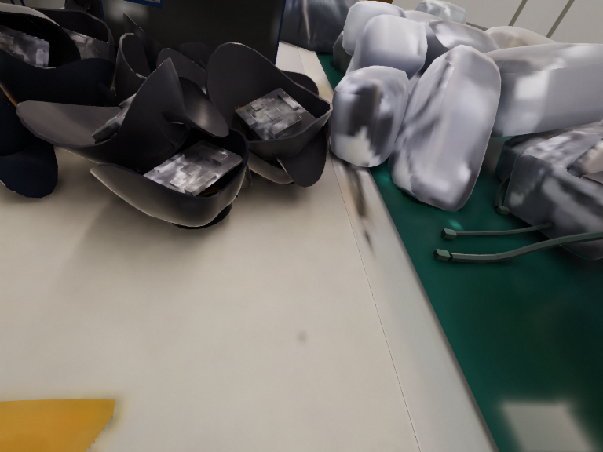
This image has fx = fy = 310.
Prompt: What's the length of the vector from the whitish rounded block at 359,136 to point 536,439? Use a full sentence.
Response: The straight-line distance between the whitish rounded block at 359,136 and point 536,439 is 257 millimeters.

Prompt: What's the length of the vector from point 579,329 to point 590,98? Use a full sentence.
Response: The straight-line distance between point 579,329 and point 590,98 is 263 millimeters.

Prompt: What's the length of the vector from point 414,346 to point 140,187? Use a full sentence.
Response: The straight-line distance between point 414,346 and point 140,187 is 175 millimeters.

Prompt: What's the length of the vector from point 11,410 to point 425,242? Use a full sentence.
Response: The straight-line distance between point 11,410 and point 425,242 is 274 millimeters.

